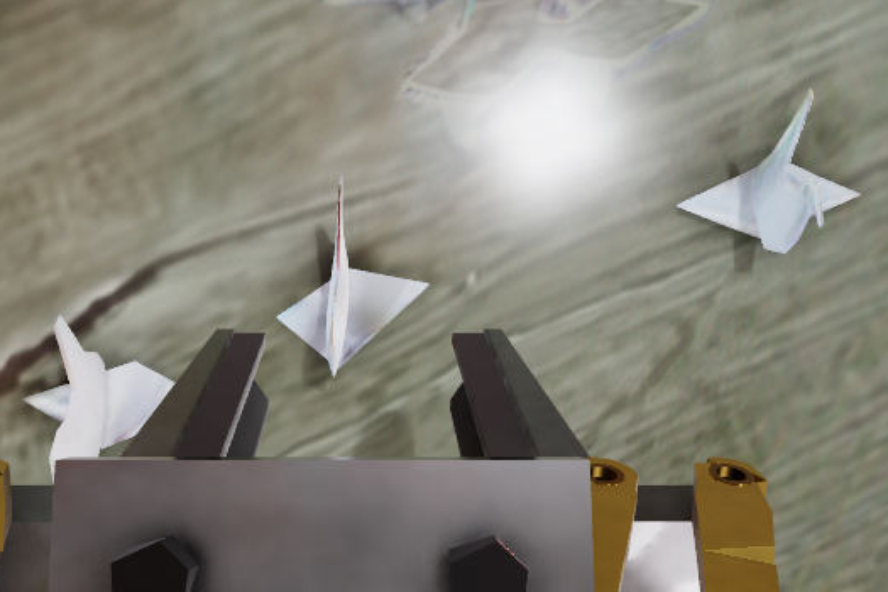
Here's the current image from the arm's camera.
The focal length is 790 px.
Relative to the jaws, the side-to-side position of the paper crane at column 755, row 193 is 5.0 inches right.
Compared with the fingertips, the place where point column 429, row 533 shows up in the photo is lower.
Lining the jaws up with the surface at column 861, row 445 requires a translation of 6.4 inches right and 1.9 inches down.
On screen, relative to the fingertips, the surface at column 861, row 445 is lower.
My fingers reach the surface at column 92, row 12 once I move 3.6 inches left, 3.4 inches up and 4.0 inches forward.
